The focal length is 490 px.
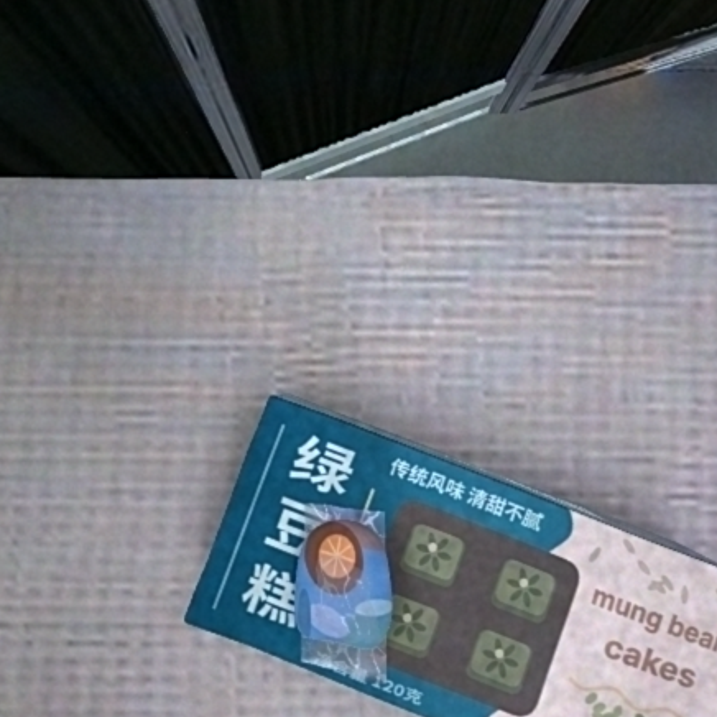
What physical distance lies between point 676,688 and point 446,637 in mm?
90

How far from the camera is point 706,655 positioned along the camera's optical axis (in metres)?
0.191

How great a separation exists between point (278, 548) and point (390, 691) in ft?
0.225

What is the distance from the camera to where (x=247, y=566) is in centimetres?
18.8

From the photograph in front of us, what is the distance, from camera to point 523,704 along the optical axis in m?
0.187

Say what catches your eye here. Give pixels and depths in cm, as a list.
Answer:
- small blue packet (341, 610): 17.5 cm

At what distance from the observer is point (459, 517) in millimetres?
192

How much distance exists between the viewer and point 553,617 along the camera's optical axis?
190 mm

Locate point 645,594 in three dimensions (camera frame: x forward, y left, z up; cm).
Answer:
(19.1, -11.0, -9.5)

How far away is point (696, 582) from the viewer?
0.192m

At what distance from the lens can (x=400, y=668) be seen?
0.613ft

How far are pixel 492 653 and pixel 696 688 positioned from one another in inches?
3.13

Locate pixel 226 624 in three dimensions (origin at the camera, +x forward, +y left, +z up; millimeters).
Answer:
(187, 52, -106)

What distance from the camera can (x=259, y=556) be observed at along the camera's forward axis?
18.9 centimetres
